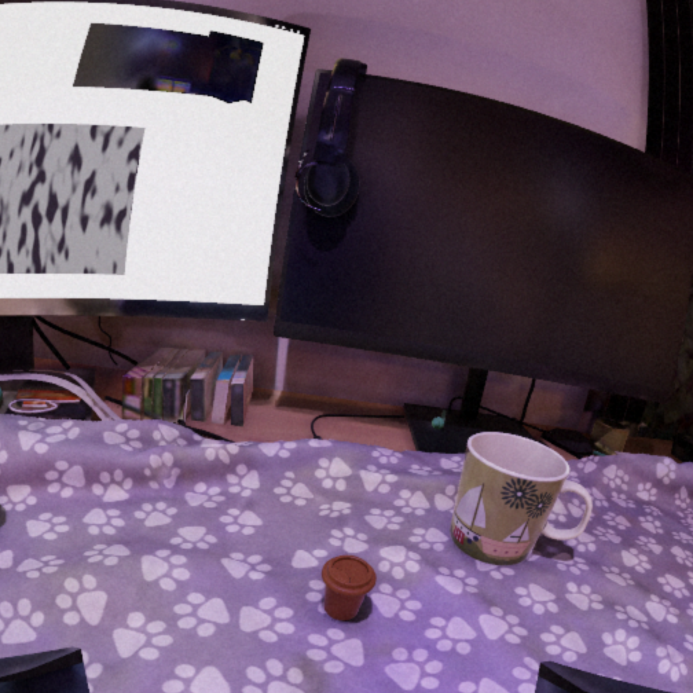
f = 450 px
**Question:** What's the camera depth reading for the black headphones @ (330,161)?
**Answer:** 46.0 cm.

**Question:** What's the camera depth reading for the coffee cup @ (484,513)?
**Answer:** 31.3 cm.

**Question:** What's the camera depth reading for the surface at (222,286)?
**Answer:** 50.2 cm.

**Question:** What's the camera depth reading for the dark monitor @ (553,213)?
**Answer:** 51.9 cm.

**Question:** What's the camera depth reading for the lit monitor @ (140,180)?
**Answer:** 43.7 cm.

